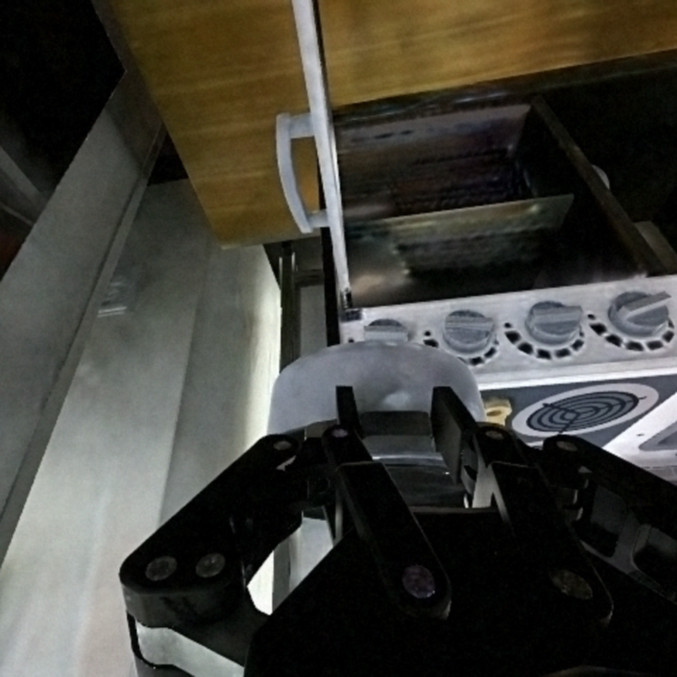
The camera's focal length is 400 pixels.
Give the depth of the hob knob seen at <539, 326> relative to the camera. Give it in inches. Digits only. 13.4
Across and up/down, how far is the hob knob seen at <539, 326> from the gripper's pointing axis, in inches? 6.2 to the right and 0.4 down
